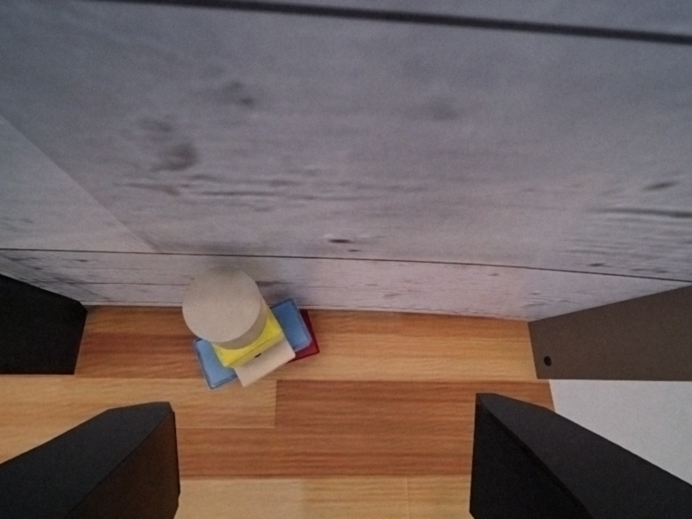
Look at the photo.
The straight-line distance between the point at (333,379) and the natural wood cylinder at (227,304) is 144 millimeters.
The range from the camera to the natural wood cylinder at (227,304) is 125 millimeters.
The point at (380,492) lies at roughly 231 millimeters from the camera.
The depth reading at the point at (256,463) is 225 millimeters.
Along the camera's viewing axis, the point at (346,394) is 246 millimeters out.
